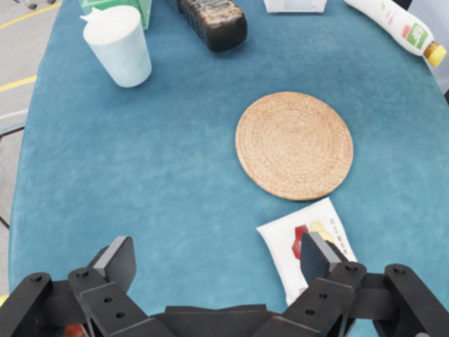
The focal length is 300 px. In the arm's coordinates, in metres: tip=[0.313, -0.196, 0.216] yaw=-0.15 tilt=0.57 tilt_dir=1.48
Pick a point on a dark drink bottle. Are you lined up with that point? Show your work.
Dark drink bottle: at (216, 18)
Spot straight below the gripper: (226, 271)
Error right in the image: about -0.001 m
Error up in the image: about 0.328 m
Image right, in the arm's axes = (cos(yaw), sin(yaw)) = (cos(-0.15), sin(-0.15)) = (0.989, -0.149)
Image up, in the arm's axes = (-sin(yaw), cos(yaw)) = (0.149, 0.989)
Move = error right * image right + error up * image up = -0.001 * (0.989, -0.149) + 0.328 * (0.149, 0.989) = (0.048, 0.325) m
New position = tip + move = (0.313, -0.196) + (0.048, 0.325) = (0.361, 0.129) m
Distance to move = sqrt(0.048^2 + 0.325^2) = 0.329 m
Lined up (within 0.02 m)? 0.329 >= 0.02, so no
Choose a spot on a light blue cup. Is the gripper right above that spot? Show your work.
Light blue cup: at (136, 70)
Spot straight below the gripper: (226, 271)
Error right in the image: about -0.119 m
Error up in the image: about 0.269 m
Image right, in the arm's axes = (cos(yaw), sin(yaw)) = (cos(-0.15), sin(-0.15)) = (0.989, -0.149)
Image up, in the arm's axes = (-sin(yaw), cos(yaw)) = (0.149, 0.989)
Move = error right * image right + error up * image up = -0.119 * (0.989, -0.149) + 0.269 * (0.149, 0.989) = (-0.078, 0.284) m
New position = tip + move = (0.313, -0.196) + (-0.078, 0.284) = (0.235, 0.088) m
Distance to move = sqrt((-0.078)^2 + 0.284^2) = 0.295 m
Lined up (within 0.02 m)? 0.295 >= 0.02, so no
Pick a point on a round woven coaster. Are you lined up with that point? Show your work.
Round woven coaster: at (280, 136)
Spot straight below the gripper: (226, 271)
Error right in the image: about 0.073 m
Error up in the image: about 0.164 m
Image right, in the arm's axes = (cos(yaw), sin(yaw)) = (cos(-0.15), sin(-0.15)) = (0.989, -0.149)
Image up, in the arm's axes = (-sin(yaw), cos(yaw)) = (0.149, 0.989)
Move = error right * image right + error up * image up = 0.073 * (0.989, -0.149) + 0.164 * (0.149, 0.989) = (0.097, 0.151) m
New position = tip + move = (0.313, -0.196) + (0.097, 0.151) = (0.410, -0.045) m
Distance to move = sqrt(0.097^2 + 0.151^2) = 0.179 m
Lined up (within 0.02 m)? 0.179 >= 0.02, so no
